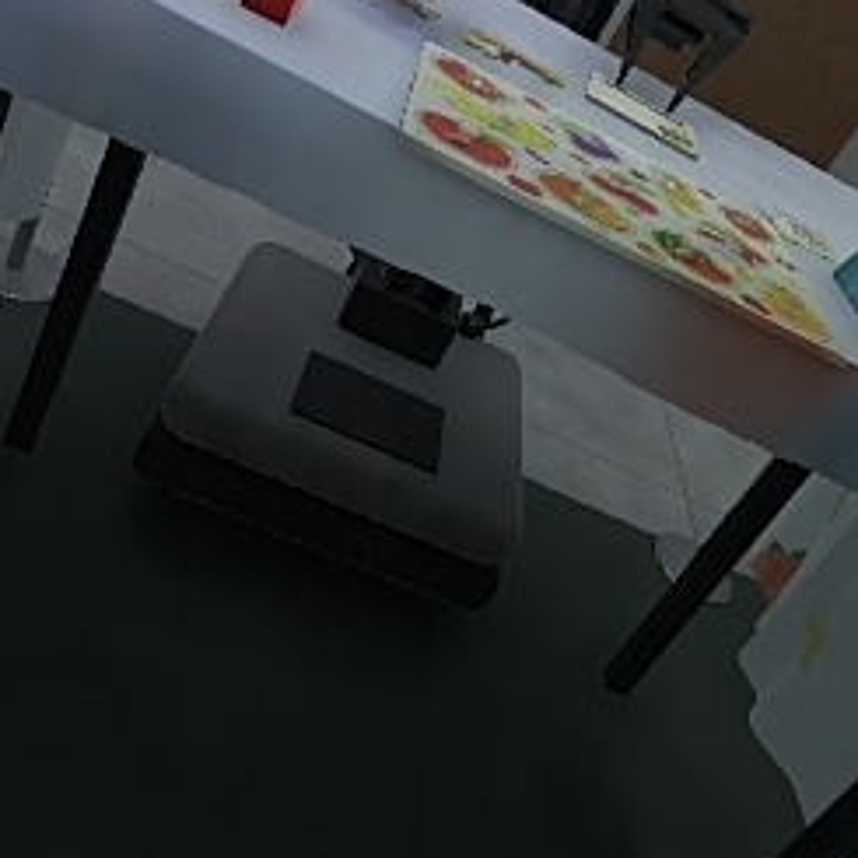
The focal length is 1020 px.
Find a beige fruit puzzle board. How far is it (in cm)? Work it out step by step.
Position in the image: (432, 85)
Edge pixels: (410, 89), (822, 309)
Size in pixels = sqrt((822 - 410)**2 + (309 - 89)**2) = 467 px
True size ~ 28.4 cm
Depth = focal length * true size / size in pixels = 1020 * 28.4 / 467 = 62.0 cm
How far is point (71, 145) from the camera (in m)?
1.929
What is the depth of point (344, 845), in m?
1.030
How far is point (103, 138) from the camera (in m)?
2.013
